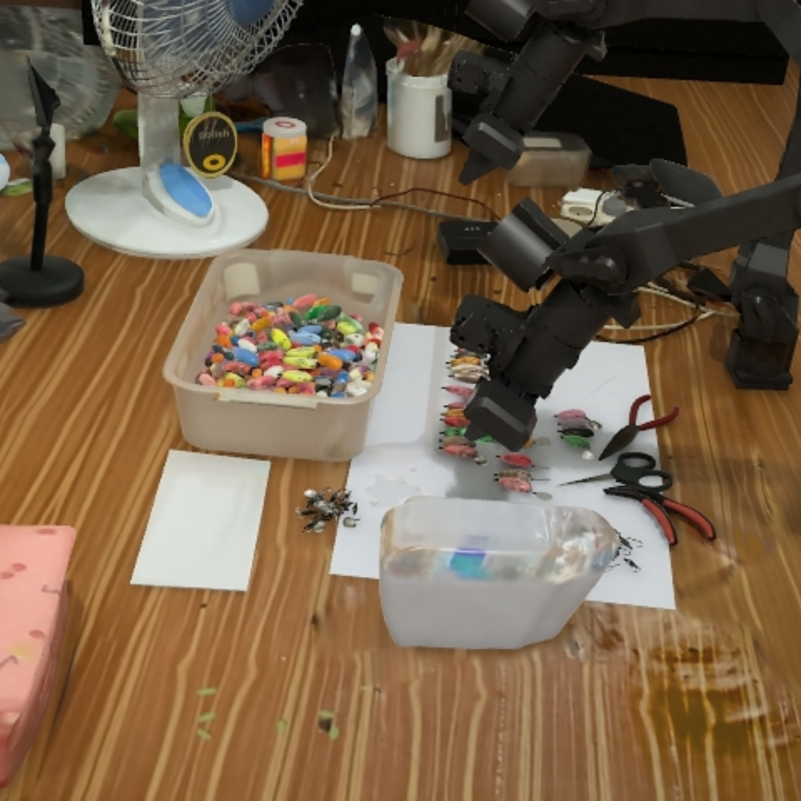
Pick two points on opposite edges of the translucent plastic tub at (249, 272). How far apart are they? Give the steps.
Actual size ≈ 21.6 cm
Edge pixels: (173, 342), (386, 363)
Apparent size = sqrt((386 - 173)^2 + (363 - 342)^2) = 214 px
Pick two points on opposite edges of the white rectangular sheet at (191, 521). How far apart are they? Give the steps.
Actual size ≈ 10.4 cm
Edge pixels: (150, 514), (257, 533)
Apparent size = sqrt((257 - 150)^2 + (533 - 514)^2) = 109 px
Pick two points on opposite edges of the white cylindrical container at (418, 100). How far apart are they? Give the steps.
Actual size ≈ 9.5 cm
Edge pixels: (387, 107), (450, 107)
Apparent size = 450 - 387 = 63 px
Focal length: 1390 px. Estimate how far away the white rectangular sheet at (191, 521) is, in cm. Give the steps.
Distance = focal length * actual size / apparent size = 1390 * 10.4 / 109 = 132.6 cm
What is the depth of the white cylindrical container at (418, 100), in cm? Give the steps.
Distance = focal length * actual size / apparent size = 1390 * 9.5 / 63 = 209.6 cm
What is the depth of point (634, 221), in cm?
116.9
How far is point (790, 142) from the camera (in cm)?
145.1
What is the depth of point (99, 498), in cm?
131.4
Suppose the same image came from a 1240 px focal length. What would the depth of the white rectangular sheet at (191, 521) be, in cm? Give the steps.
Distance = focal length * actual size / apparent size = 1240 * 10.4 / 109 = 118.3 cm
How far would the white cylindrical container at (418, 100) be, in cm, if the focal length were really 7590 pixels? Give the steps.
Distance = focal length * actual size / apparent size = 7590 * 9.5 / 63 = 1144.5 cm
